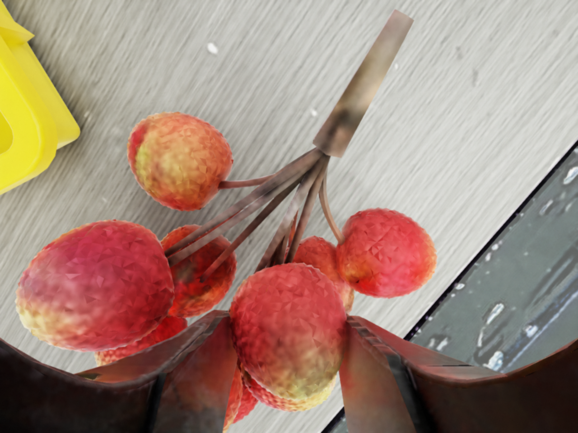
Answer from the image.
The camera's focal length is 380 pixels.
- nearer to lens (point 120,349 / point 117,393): point 117,393
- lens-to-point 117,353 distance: 158 mm
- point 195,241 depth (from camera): 155 mm
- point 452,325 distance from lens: 239 mm
